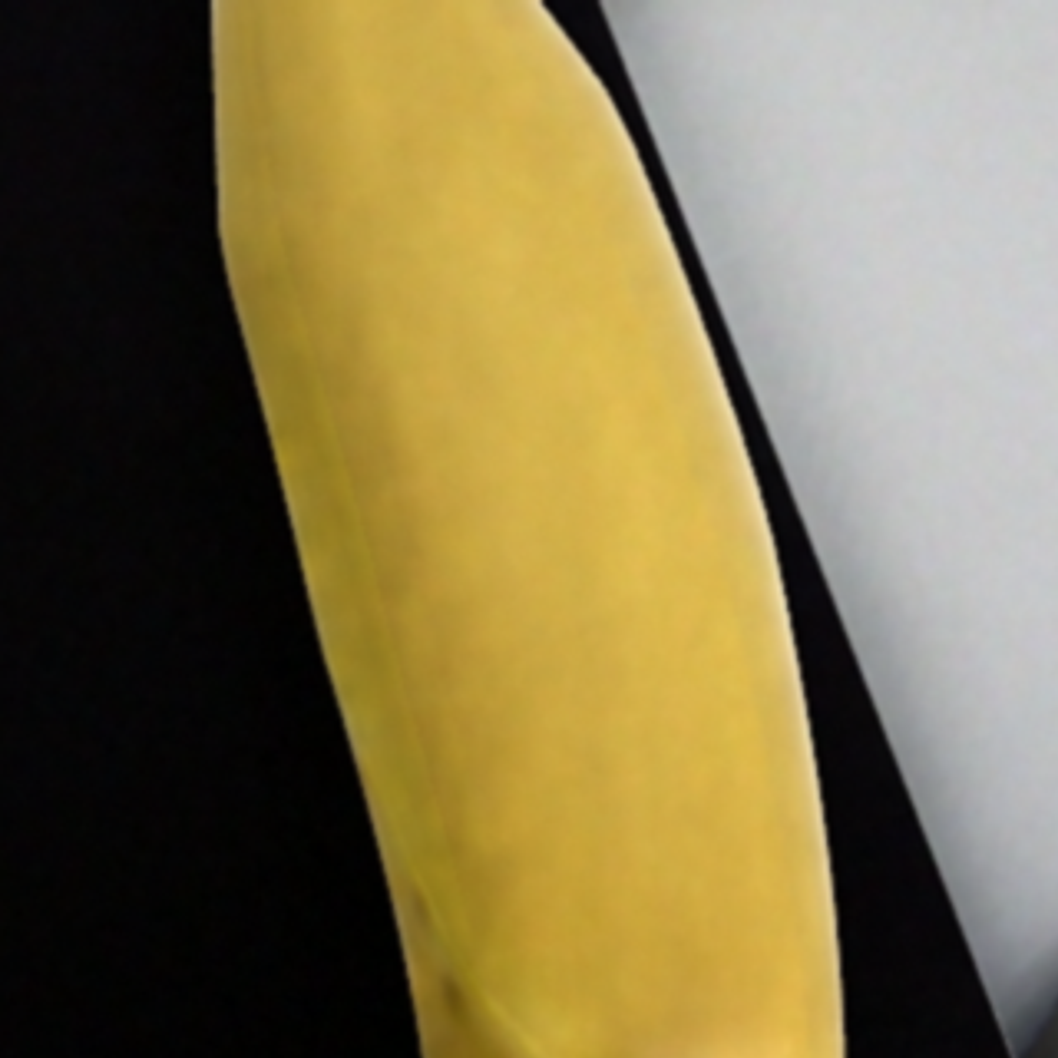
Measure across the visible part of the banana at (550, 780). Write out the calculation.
Actual size ≈ 3.1 cm
Opposite edges: (371, 807), (809, 742)
Apparent size = √((809 − 371)² + (807 − 742)²) = 443 px
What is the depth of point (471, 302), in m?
0.146
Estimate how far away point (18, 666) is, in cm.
22.2
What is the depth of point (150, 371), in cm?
21.0
